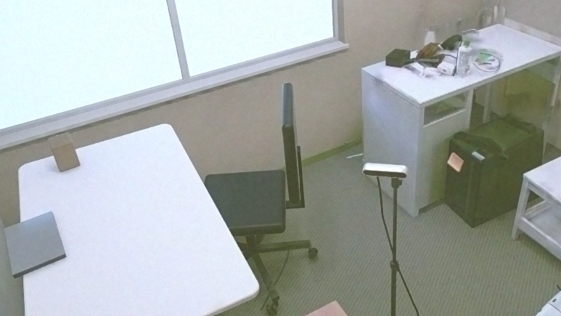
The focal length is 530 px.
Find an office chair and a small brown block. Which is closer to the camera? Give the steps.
Office chair: pixel (237, 199), depth: about 253.4 cm
Small brown block: pixel (60, 147), depth: about 227.0 cm
Comparison: 227.0 < 253.4
Closer to the camera: small brown block
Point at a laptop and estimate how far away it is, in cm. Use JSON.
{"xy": [29, 245], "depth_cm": 190.9}
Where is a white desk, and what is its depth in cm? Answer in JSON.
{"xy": [400, 110], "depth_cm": 281.8}
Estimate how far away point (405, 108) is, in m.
2.772
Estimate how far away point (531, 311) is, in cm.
245.7
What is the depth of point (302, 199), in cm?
253.6
